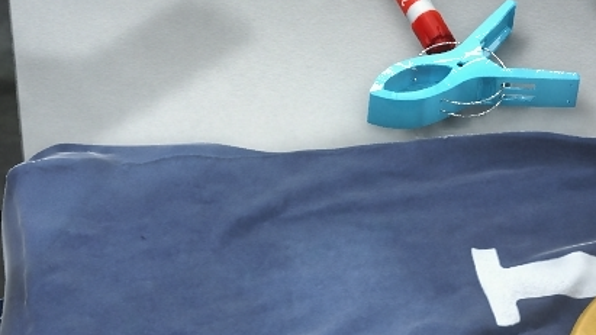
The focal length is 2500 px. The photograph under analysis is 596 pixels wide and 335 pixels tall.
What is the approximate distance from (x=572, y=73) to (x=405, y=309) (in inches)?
7.97

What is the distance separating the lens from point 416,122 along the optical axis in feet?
4.69

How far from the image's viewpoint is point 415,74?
1.45m

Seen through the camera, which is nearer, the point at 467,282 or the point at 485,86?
the point at 467,282

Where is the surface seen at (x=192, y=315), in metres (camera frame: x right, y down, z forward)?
(-0.055, 0.077, 1.310)

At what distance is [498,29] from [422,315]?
24.1 cm

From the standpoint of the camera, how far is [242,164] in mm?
1400

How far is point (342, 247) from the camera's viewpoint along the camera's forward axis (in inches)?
53.21

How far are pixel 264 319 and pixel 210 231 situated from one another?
0.241ft

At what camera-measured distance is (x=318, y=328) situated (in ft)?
4.28

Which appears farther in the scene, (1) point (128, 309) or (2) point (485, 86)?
(2) point (485, 86)

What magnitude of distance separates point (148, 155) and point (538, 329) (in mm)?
245

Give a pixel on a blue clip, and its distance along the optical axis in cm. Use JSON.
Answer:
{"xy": [406, 108], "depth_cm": 141.9}

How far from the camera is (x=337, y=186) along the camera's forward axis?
4.550 ft

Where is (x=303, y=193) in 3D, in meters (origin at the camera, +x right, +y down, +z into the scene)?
(0.003, 0.014, 1.380)

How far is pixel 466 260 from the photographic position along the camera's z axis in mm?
1348

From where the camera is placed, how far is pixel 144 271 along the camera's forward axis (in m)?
1.33
